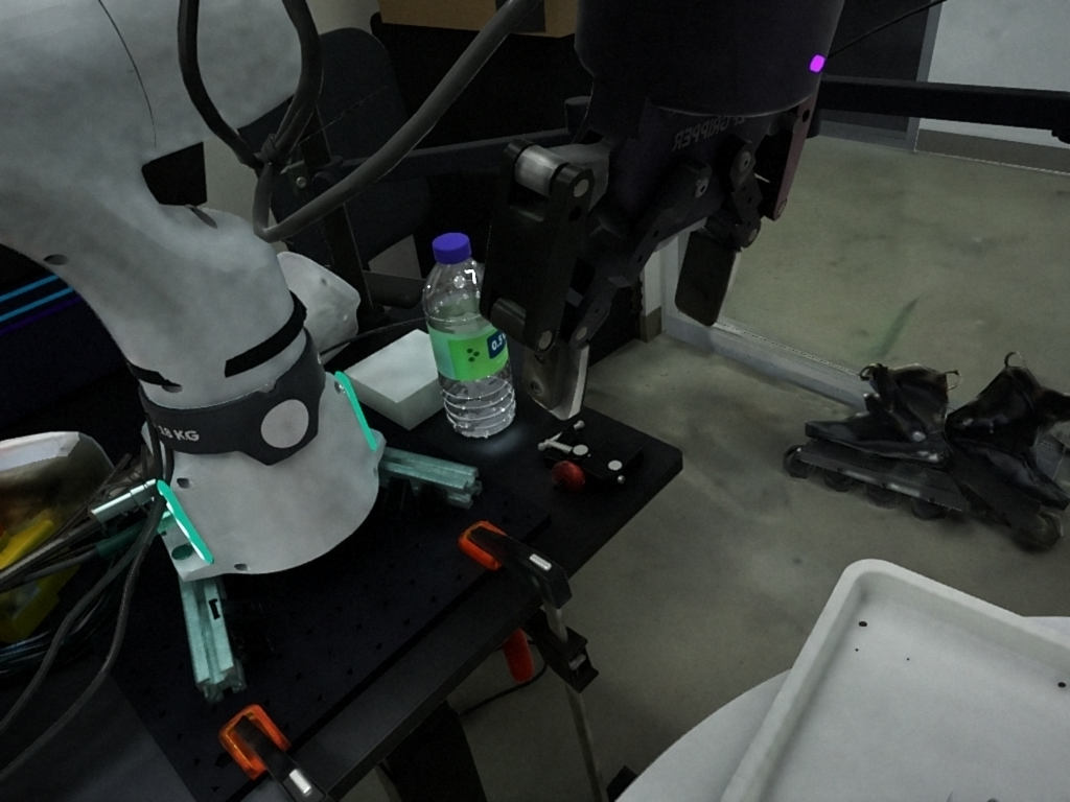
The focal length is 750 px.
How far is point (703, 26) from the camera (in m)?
0.186
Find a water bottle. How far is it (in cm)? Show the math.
Position in the image: (484, 391)
Edge pixels: (445, 233), (488, 435)
Apparent size = √((488 - 445)² + (435 - 233)²) = 207 px
Physical size ≈ 18.9 cm
Distance from the camera = focal length · physical size / apparent size = 750 · 18.9 / 207 = 68.5 cm
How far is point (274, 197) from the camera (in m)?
1.348
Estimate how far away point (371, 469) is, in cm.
59.7
